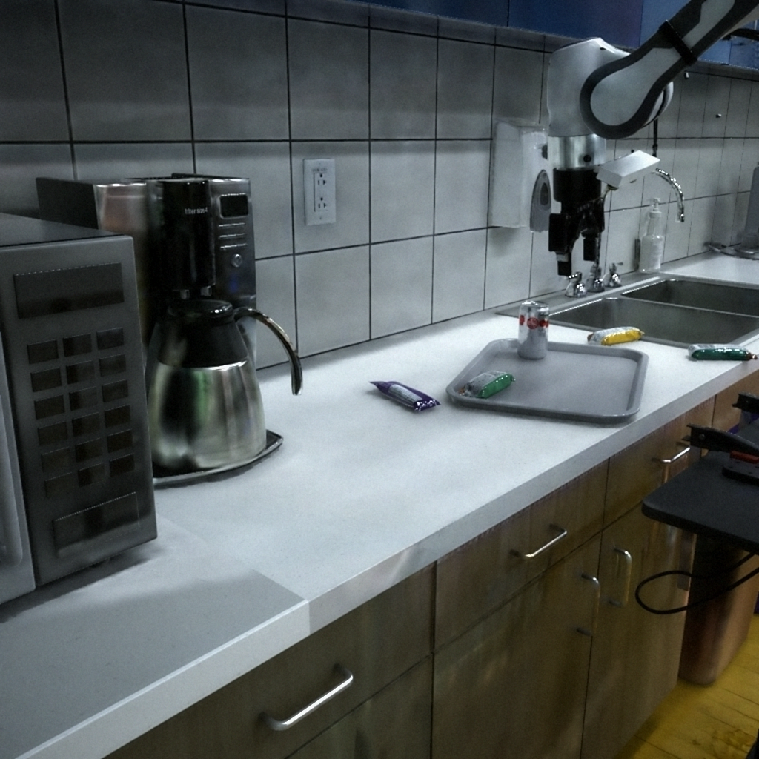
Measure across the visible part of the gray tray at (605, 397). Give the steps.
Physical size ≈ 30.3 cm
Edges: (463, 369), (643, 389)
Apparent size = √((643 - 463)² + (389 - 369)²) = 181 px
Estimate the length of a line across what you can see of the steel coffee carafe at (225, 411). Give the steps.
Physical size ≈ 19.4 cm
Edges: (222, 314), (227, 469)
Apparent size = √((227 - 222)² + (469 - 314)²) = 155 px
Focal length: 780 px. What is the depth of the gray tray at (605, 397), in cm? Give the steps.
Distance from the camera = focal length · physical size / apparent size = 780 · 30.3 / 181 = 130.6 cm
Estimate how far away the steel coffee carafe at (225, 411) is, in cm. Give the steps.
Distance from the camera = focal length · physical size / apparent size = 780 · 19.4 / 155 = 97.6 cm
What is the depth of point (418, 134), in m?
1.62
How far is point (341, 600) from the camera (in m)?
0.76
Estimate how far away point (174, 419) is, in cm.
95.7
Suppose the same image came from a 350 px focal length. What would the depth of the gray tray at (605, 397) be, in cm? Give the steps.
Distance from the camera = focal length · physical size / apparent size = 350 · 30.3 / 181 = 58.6 cm
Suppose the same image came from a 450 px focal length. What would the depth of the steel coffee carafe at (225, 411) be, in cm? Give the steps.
Distance from the camera = focal length · physical size / apparent size = 450 · 19.4 / 155 = 56.3 cm
